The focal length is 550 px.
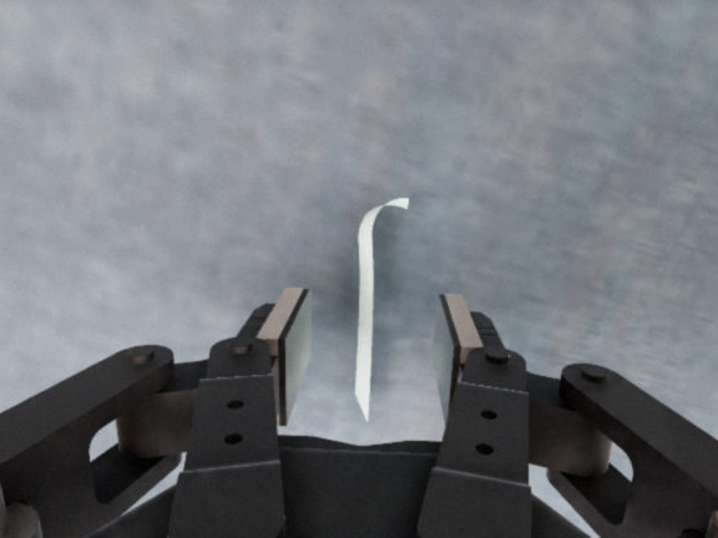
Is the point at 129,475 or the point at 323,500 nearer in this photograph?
the point at 323,500

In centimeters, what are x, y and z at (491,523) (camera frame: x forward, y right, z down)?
(5.9, 1.4, 2.8)

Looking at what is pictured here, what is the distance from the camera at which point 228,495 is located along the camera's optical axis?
0.063m

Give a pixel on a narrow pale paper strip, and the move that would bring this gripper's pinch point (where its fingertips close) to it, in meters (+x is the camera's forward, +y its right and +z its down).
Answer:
(363, 321), offset (0.020, -0.002, -0.001)

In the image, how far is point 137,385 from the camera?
10.2cm

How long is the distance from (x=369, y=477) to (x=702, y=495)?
48 millimetres

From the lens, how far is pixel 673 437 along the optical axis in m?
0.088

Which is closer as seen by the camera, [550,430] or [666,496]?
[666,496]

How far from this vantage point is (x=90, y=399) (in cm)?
9.6

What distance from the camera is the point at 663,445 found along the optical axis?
0.086 metres

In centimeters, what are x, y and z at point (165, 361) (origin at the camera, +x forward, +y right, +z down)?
(10.9, -3.8, 1.8)

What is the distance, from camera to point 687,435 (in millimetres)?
88

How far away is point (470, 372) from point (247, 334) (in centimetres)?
5.6

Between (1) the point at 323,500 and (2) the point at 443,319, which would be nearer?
(1) the point at 323,500

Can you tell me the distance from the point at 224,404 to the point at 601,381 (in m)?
0.070

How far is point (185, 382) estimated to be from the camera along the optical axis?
0.367ft

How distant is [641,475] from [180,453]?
0.089 m

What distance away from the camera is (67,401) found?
0.313 ft
